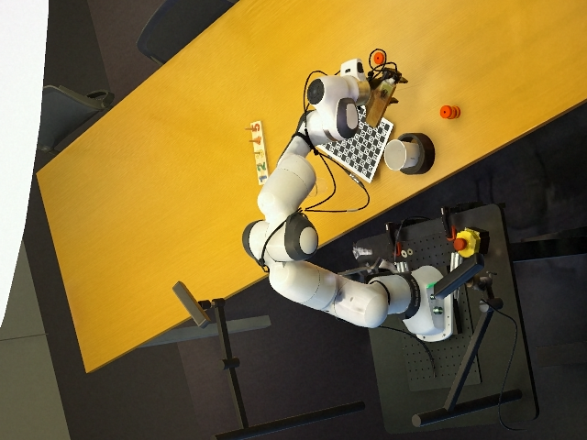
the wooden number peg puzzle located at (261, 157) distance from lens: 400 centimetres
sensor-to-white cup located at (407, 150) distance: 339 centimetres
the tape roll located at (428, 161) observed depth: 343 centimetres
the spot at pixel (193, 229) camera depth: 433 centimetres
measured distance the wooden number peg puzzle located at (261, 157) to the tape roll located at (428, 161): 76 centimetres
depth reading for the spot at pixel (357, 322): 320 centimetres
